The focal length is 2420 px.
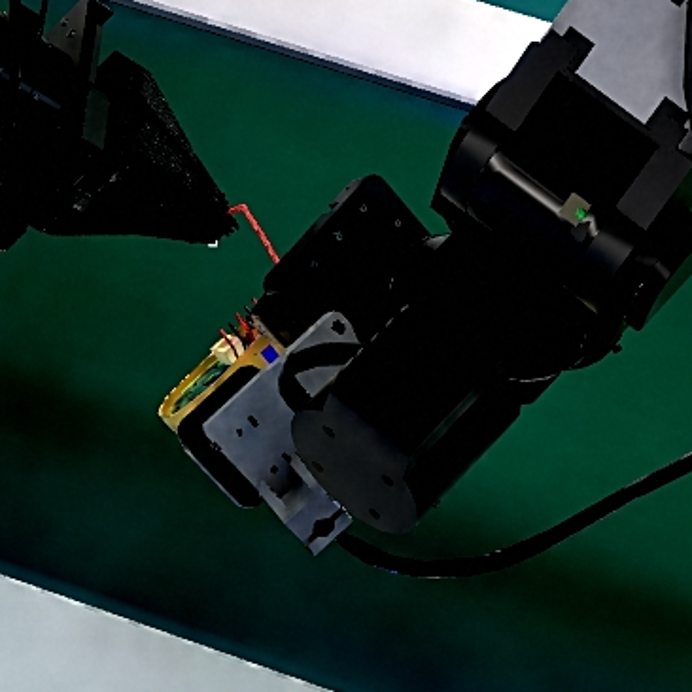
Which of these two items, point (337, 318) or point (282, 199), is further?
point (282, 199)

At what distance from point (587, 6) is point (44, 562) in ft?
1.502

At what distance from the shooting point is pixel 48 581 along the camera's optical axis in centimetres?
111.5

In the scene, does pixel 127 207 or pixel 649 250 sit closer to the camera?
pixel 649 250

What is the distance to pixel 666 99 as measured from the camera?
76.6 centimetres

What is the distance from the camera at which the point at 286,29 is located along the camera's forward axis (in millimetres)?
1157

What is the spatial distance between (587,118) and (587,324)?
0.071 metres

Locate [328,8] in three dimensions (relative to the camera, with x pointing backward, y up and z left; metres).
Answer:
(-1.158, 0.161, 0.009)

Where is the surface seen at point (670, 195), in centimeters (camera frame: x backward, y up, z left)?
(-76.9, 4.8, -10.3)

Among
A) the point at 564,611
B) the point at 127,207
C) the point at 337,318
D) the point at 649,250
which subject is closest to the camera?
the point at 649,250

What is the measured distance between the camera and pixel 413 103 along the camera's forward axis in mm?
1156

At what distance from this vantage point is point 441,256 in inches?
32.52

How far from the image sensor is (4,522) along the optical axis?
1.124 metres

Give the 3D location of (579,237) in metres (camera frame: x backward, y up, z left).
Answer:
(-0.782, 0.035, -0.075)

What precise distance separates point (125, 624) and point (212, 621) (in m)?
0.040

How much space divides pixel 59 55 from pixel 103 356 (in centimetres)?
19.8

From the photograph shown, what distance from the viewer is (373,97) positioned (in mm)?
1159

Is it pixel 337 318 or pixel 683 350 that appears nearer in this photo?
pixel 337 318

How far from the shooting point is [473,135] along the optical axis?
31.04 inches

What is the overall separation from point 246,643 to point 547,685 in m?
0.137

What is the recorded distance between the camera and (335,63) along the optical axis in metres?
1.155

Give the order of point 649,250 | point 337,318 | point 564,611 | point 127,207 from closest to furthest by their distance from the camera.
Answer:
point 649,250
point 337,318
point 127,207
point 564,611

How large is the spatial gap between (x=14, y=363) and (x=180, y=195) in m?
0.170
